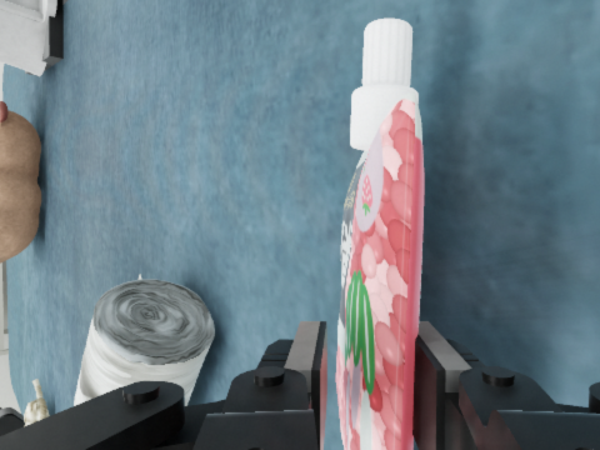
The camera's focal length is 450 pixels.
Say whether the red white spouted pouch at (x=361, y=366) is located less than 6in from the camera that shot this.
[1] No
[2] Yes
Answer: [2] Yes
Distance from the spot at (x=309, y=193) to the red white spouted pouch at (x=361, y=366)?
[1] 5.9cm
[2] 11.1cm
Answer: [2] 11.1cm
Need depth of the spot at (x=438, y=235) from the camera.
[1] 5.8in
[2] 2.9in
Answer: [1] 5.8in
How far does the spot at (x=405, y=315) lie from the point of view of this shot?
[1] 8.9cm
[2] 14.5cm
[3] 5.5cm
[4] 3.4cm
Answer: [1] 8.9cm
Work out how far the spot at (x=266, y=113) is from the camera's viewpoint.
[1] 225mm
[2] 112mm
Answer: [1] 225mm
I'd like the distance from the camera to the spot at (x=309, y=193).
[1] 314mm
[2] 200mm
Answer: [2] 200mm
